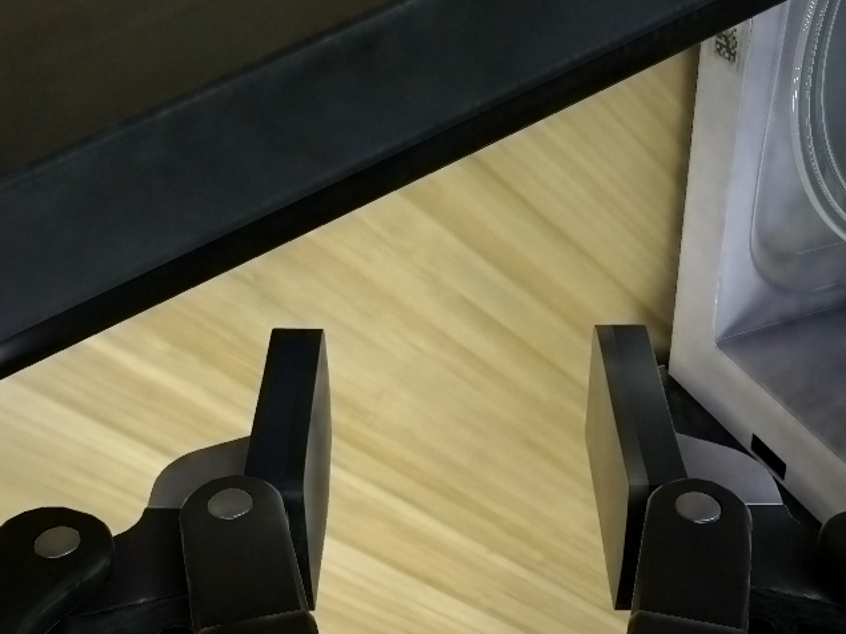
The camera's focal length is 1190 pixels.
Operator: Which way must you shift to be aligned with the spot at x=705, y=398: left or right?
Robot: right
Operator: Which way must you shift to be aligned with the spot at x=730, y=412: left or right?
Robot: right
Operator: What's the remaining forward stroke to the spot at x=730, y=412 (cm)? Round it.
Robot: 30
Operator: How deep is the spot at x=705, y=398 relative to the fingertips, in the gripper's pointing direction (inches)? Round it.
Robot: 13
